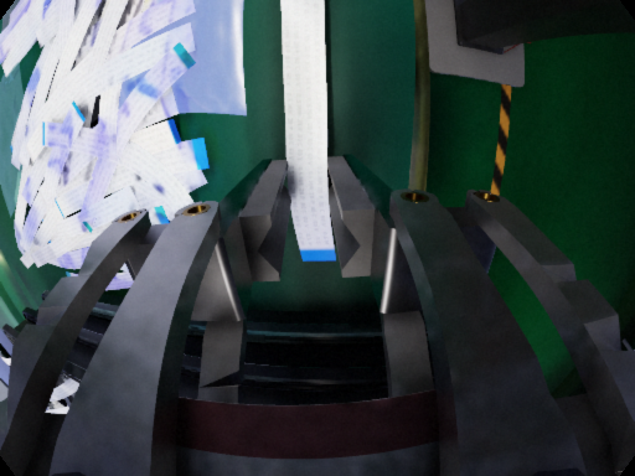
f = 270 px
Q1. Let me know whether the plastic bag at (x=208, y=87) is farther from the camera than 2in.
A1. yep

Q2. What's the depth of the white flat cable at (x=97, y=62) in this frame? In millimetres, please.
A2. 90mm

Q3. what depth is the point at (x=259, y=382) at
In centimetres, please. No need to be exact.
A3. 12cm

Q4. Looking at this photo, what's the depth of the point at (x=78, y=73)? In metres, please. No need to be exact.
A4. 0.09m

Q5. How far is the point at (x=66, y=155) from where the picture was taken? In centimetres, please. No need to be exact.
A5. 11cm

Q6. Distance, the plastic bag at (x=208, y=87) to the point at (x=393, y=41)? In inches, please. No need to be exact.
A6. 4in

